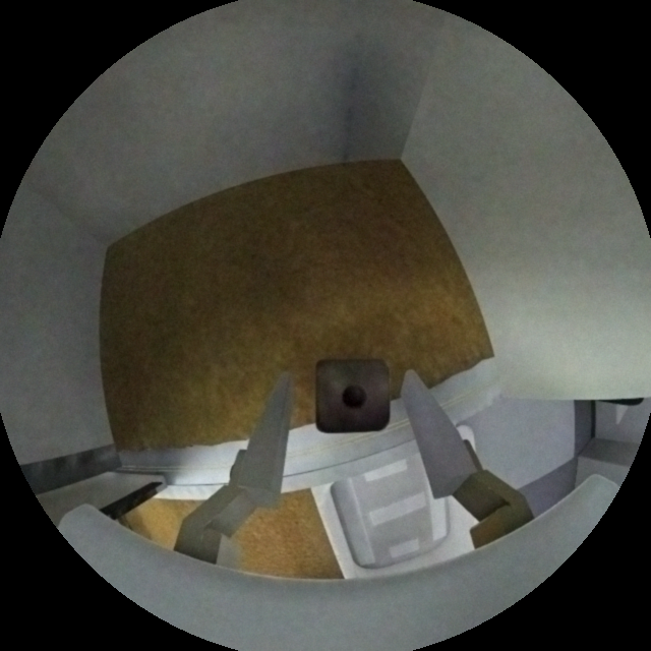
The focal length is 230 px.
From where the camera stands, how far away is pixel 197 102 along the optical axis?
0.12m

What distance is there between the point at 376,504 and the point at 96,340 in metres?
0.58

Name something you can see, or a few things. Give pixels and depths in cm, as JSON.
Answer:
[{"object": "dark block", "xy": [366, 389], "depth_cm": 10.3}]

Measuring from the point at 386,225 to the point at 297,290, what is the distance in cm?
12.7

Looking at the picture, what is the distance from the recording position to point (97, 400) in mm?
179

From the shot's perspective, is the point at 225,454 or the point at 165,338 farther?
the point at 165,338

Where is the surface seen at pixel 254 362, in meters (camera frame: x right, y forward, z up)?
(-0.066, 0.209, -0.035)

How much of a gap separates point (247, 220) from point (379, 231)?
0.15 m

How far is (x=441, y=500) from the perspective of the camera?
1.233 feet

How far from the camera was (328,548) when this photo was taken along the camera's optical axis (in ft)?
1.18

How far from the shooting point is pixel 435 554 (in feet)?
1.06

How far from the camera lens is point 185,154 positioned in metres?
0.18

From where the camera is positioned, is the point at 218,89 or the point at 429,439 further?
the point at 218,89

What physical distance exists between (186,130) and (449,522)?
839 mm

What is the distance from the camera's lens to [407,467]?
39.7 centimetres

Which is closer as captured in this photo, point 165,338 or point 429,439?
point 429,439

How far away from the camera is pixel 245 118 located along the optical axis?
163mm

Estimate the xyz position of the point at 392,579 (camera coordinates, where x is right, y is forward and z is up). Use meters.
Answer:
(0.015, 0.028, -0.058)
